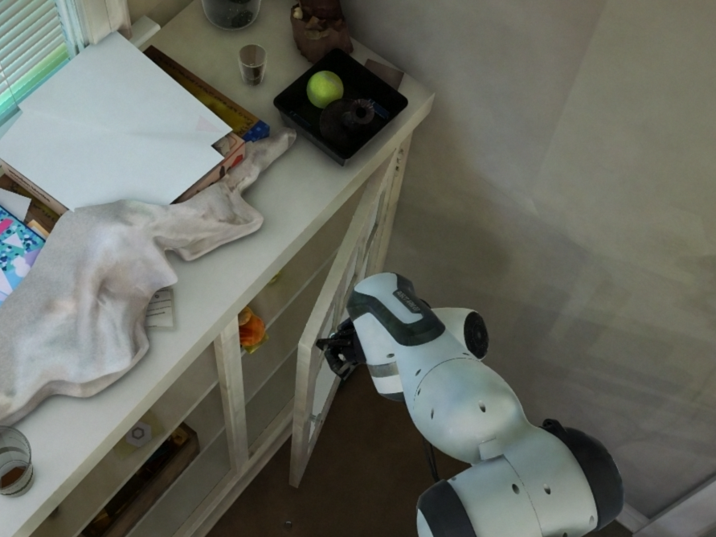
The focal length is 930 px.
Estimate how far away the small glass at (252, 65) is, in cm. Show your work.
True size: about 7.3 cm
Edge pixels: (252, 43), (252, 86)
Size in pixels = 86 - 43 = 43 px
Distance from the camera = focal length * true size / size in pixels = 930 * 7.3 / 43 = 157.9 cm
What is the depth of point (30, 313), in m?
1.358
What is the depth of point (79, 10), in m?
1.454
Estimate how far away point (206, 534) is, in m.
2.374
